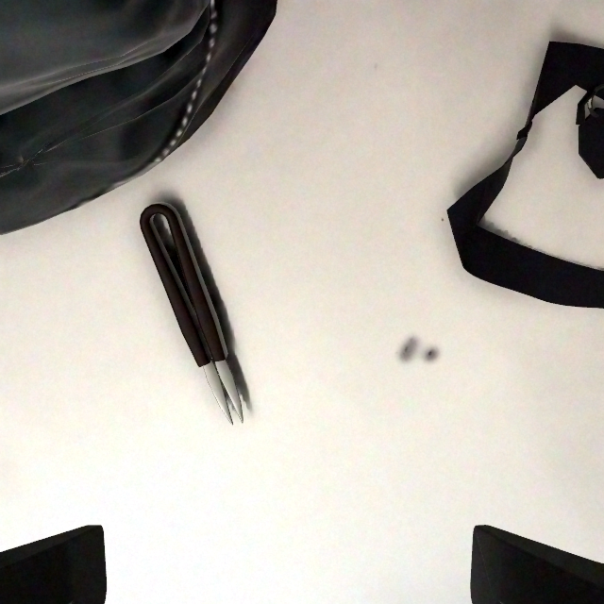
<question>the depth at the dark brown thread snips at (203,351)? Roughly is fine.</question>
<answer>~28 cm</answer>
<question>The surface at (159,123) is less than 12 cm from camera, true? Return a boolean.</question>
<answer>false</answer>
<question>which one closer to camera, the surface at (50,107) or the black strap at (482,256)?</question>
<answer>the surface at (50,107)</answer>
